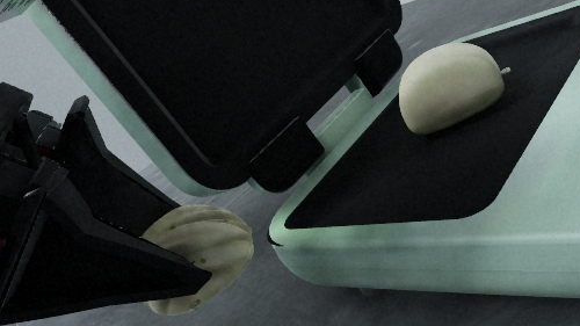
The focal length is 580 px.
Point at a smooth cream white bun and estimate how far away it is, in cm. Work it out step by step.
Location: (430, 107)
Edge pixels: (400, 108), (495, 60)
Apparent size = √((495 − 400)² + (108 − 60)²) = 106 px
True size ≈ 6.1 cm
Distance from the camera = focal length × true size / apparent size = 580 × 6.1 / 106 = 33.4 cm
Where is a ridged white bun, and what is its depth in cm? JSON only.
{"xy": [222, 252], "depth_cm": 24.9}
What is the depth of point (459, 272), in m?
0.258
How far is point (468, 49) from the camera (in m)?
0.345
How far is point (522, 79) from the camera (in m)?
0.371
